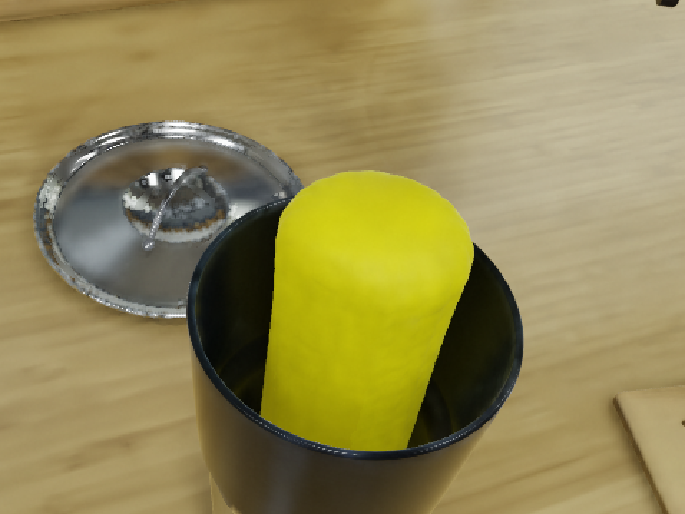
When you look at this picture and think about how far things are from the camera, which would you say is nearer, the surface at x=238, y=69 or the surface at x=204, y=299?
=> The surface at x=204, y=299 sits closer.
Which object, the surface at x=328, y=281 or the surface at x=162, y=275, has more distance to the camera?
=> That's the surface at x=162, y=275.
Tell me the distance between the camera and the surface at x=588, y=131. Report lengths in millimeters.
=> Around 481 millimeters.
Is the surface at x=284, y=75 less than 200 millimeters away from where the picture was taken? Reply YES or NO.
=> NO
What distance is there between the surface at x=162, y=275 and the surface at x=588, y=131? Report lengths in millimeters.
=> Roughly 244 millimeters in a straight line.
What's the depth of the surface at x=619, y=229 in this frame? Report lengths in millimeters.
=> About 432 millimeters.
